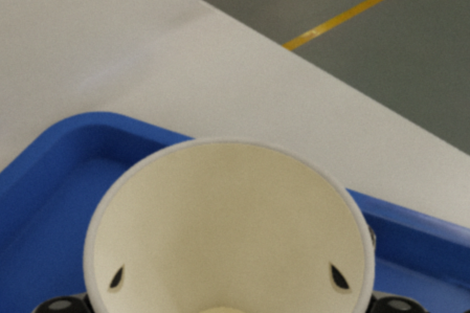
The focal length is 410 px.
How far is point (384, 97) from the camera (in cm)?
158.0
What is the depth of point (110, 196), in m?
0.122
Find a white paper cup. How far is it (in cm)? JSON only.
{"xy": [216, 274], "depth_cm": 18.9}
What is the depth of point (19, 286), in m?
0.282
